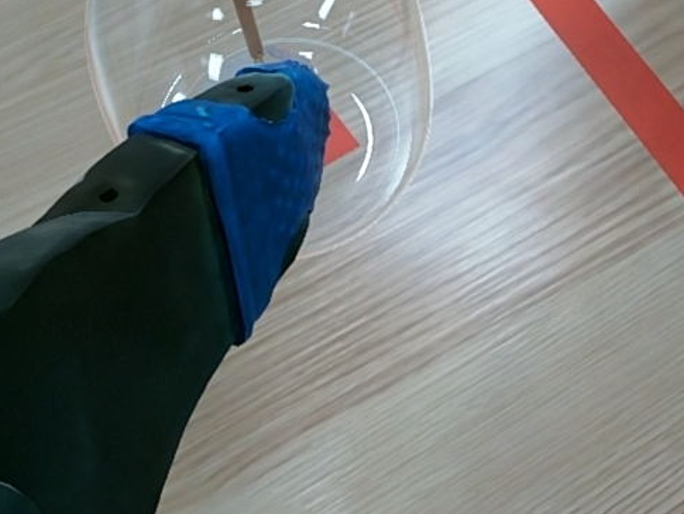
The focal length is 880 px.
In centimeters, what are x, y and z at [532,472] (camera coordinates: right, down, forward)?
(5.5, 6.1, 25.3)

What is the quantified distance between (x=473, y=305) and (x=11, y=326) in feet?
0.704

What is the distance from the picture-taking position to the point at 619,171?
283 mm

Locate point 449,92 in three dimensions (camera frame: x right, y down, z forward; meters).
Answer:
(0.037, -0.056, 0.298)

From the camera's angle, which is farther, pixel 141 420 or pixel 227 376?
pixel 227 376

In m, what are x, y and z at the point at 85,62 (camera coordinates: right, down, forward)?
(-0.089, -0.068, 0.312)

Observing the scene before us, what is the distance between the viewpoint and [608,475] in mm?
251

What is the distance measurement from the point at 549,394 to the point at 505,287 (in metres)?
0.035

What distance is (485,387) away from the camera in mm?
263

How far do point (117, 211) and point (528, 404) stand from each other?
0.197 m

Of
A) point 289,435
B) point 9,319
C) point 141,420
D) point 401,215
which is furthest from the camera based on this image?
point 401,215

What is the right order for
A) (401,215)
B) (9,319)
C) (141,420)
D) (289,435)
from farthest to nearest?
(401,215), (289,435), (141,420), (9,319)

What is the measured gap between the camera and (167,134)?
9.0 cm

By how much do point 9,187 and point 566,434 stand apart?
19.3 cm

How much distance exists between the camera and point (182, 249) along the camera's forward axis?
0.305ft

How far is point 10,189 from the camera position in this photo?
0.297 meters

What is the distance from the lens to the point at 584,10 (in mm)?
305

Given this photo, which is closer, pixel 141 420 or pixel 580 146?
pixel 141 420

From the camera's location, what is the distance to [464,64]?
30.1cm

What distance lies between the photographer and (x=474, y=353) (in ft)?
0.874

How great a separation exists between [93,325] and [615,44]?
26.2 cm

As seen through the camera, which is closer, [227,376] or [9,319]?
[9,319]

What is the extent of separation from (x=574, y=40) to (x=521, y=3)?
0.079ft
